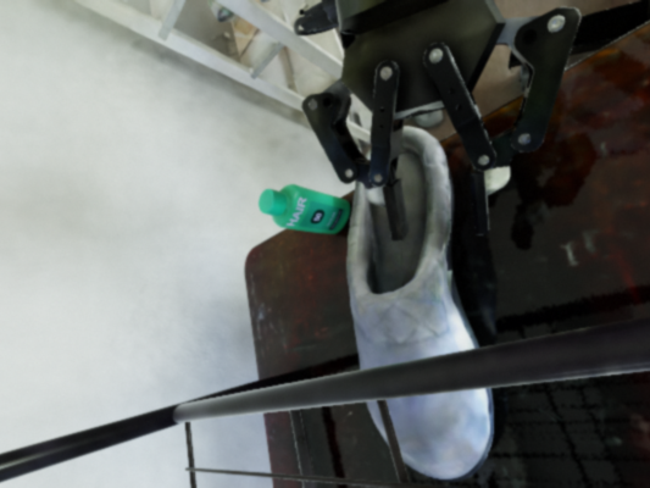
the surface at (565, 295) depth estimate: 210 mm
the surface at (573, 28) depth estimate: 136 mm
farther item, the black metal shoe rack at (617, 344) vs the green bottle at (306, 218): the green bottle
the surface at (581, 351)-the surface at (572, 127) closer to camera: the surface at (581, 351)
